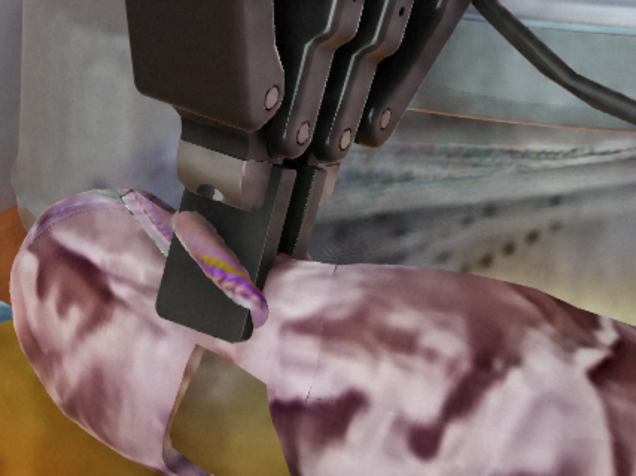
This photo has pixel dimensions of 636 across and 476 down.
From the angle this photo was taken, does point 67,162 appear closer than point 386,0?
No

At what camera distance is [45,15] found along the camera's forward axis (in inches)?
26.10

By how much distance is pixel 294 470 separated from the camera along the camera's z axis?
34.4 centimetres

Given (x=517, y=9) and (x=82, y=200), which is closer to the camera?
(x=82, y=200)

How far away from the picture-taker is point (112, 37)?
2.015 ft

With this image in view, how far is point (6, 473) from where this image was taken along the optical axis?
1.315ft

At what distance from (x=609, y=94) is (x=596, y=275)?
180 mm

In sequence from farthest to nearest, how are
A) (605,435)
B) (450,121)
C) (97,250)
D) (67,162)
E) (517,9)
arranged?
(67,162), (450,121), (517,9), (97,250), (605,435)

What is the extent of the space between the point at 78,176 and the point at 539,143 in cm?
19.2

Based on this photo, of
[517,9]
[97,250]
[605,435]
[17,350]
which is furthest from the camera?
[517,9]

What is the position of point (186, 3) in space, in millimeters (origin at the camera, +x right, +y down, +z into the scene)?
(-24, -43, 298)

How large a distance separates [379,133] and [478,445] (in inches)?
3.01

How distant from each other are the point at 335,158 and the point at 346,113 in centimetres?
1.0

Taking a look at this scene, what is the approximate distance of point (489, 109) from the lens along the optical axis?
0.503m

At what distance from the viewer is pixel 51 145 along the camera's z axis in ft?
2.187

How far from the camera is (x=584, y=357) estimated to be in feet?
1.131

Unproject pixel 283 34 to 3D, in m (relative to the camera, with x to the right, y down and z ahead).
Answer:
(-0.007, -0.041, 0.325)

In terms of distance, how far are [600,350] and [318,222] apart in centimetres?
24.1

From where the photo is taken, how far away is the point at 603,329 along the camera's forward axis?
355mm

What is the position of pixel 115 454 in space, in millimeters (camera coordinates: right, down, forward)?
(-54, 57, 431)

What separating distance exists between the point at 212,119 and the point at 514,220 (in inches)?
10.41

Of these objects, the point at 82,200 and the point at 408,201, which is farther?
the point at 408,201

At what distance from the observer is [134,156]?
0.616m
